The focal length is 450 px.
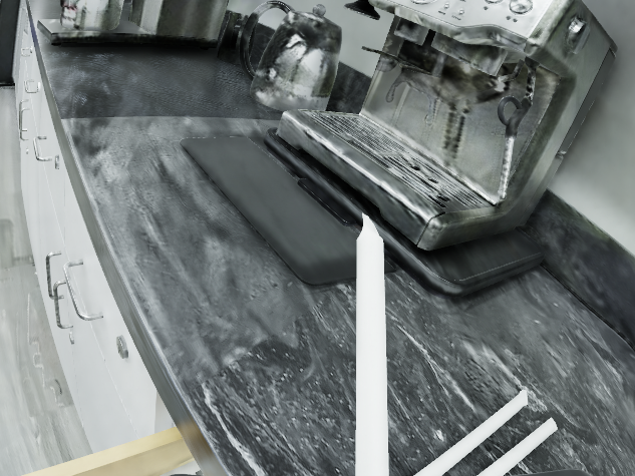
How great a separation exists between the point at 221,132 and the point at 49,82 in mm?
343

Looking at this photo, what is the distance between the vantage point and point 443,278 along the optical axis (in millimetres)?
452

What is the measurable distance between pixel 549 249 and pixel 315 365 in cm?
48.5

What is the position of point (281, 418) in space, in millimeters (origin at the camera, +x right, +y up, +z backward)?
(-25, -119, -280)

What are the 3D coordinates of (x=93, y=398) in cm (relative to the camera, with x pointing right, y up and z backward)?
(-37.9, -25.5, -65.4)

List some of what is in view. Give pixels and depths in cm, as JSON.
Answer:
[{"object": "black flat tray", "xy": [240, 161], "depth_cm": 58.6}, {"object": "silver espresso machine", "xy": [458, 44], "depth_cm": 43.9}, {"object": "drip tray", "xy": [346, 159], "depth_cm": 53.5}]

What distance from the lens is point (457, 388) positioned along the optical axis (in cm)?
35.6

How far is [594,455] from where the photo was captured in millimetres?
327

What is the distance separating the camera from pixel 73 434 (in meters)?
1.00

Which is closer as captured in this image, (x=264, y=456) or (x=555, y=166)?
(x=264, y=456)

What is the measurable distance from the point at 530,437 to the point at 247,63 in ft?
2.77

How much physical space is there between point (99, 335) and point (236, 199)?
0.779ft

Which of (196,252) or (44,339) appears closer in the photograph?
(196,252)

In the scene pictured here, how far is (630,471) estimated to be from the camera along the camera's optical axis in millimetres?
318

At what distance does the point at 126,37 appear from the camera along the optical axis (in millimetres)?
980

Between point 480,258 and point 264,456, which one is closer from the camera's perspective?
point 264,456

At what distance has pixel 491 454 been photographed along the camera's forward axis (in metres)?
0.30

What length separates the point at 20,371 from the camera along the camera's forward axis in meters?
1.09
